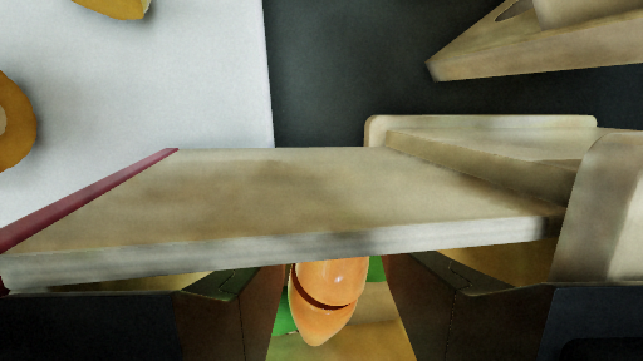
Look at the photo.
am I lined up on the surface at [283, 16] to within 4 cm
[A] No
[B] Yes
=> [A] No
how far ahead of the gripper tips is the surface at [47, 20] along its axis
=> 1.1 cm
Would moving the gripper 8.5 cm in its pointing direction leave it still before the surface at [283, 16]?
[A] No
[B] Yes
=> [A] No
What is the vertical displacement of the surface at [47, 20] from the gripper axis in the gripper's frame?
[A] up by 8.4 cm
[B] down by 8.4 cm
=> [A] up by 8.4 cm
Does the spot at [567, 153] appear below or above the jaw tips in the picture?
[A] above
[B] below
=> [A] above
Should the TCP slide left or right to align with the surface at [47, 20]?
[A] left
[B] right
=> [A] left
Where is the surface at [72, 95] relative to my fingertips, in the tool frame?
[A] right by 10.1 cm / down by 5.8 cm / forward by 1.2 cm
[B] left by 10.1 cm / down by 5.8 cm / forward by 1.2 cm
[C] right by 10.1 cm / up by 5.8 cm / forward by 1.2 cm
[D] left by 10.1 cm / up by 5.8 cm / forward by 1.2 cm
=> [D] left by 10.1 cm / up by 5.8 cm / forward by 1.2 cm
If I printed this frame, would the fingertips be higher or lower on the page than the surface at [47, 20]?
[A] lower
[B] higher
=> [A] lower
